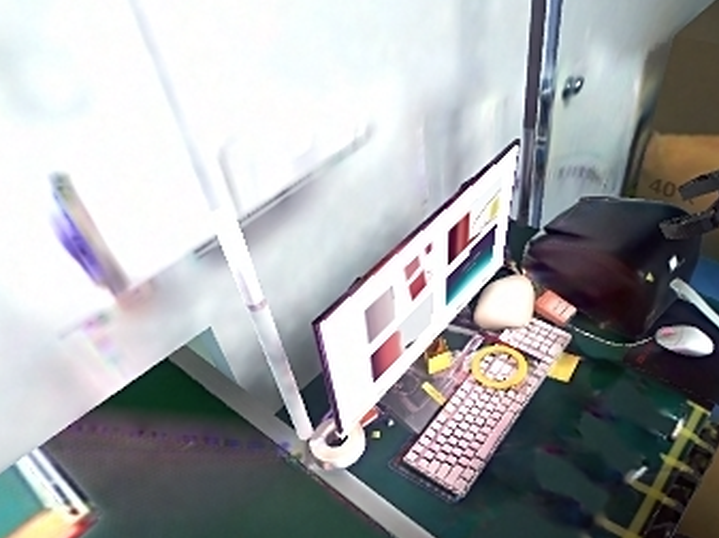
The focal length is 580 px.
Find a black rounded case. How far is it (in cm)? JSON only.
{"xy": [609, 278], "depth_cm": 114.6}
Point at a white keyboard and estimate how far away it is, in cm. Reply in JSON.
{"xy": [483, 415], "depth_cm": 106.9}
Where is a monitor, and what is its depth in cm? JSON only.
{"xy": [442, 280], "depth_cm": 105.6}
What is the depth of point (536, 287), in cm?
132.4
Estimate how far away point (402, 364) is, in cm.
108.2
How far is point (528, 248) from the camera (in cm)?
127.1
